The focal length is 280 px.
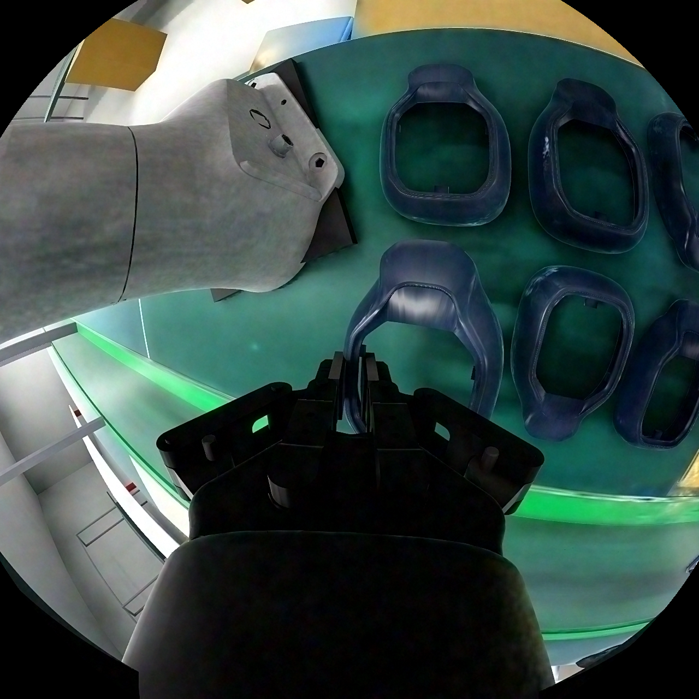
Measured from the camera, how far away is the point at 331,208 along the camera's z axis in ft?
0.628

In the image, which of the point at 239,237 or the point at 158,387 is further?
the point at 158,387

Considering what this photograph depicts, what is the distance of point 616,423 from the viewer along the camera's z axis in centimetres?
14.3

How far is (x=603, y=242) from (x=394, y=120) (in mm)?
151

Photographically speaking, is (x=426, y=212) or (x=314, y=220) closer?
(x=426, y=212)

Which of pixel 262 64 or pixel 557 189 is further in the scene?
pixel 262 64

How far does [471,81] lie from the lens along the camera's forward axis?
0.360 ft

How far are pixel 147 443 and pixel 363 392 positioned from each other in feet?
2.616

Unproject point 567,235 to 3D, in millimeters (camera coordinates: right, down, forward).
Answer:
(132, -69, 125)

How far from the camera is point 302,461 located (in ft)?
0.208

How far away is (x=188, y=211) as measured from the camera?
116mm

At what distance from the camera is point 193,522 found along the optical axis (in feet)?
0.168

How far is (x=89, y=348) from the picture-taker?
69.5 centimetres

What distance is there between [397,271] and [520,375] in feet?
0.359

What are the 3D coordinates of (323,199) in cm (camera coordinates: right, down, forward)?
(-2.0, -11.1, 18.8)

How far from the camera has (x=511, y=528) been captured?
0.230m
